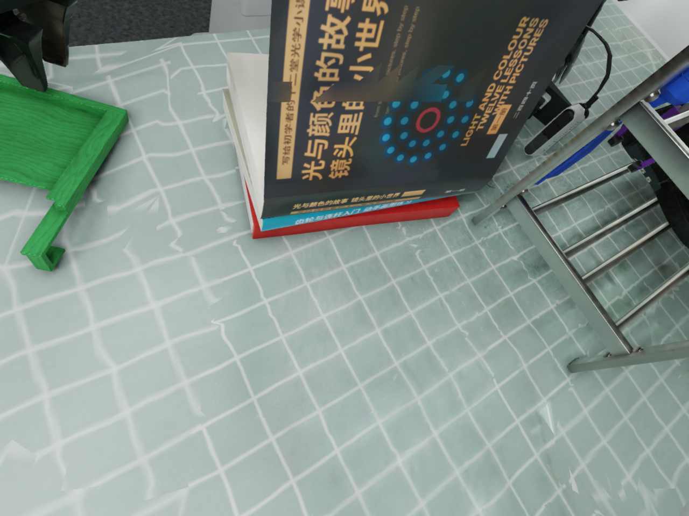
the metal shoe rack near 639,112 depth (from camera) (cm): 30
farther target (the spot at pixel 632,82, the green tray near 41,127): spot at pixel 632,82
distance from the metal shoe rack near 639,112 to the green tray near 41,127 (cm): 55
